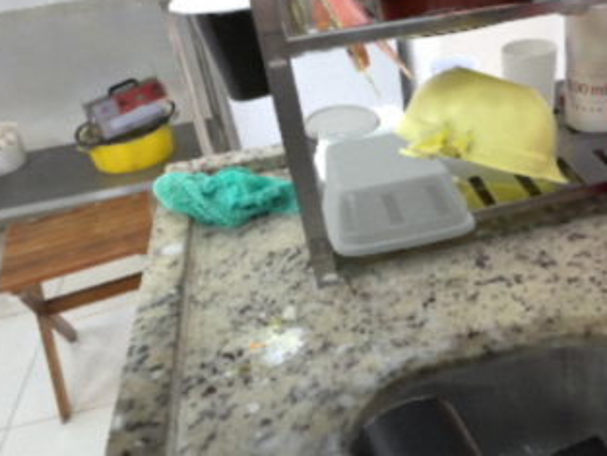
Find out if the point at 396,253 is farther than 40 cm from the camera
Answer:
Yes.
camera to the point at 117,224 distance pls
Measure in cm. Just the number.
Answer:
183.4
The wooden stool located at 117,228 vs the yellow bowl-shaped container located at 447,107, which is nearer the lens?
Answer:
yellow bowl-shaped container
Range to the clear plastic box located at 392,189? Measure in cm. Just the number.
Answer:
54.5
What's the depth of the point at 68,262 in this frame? Measure in cm. Just the number.
Answer:
171.2
What's the z-distance of the point at 406,443 from the camera? Measure in cm. Just the number.
Answer:
32.3
Determine whether the point at 233,224 or the point at 92,259 is closer to the camera.
Answer:
point at 233,224
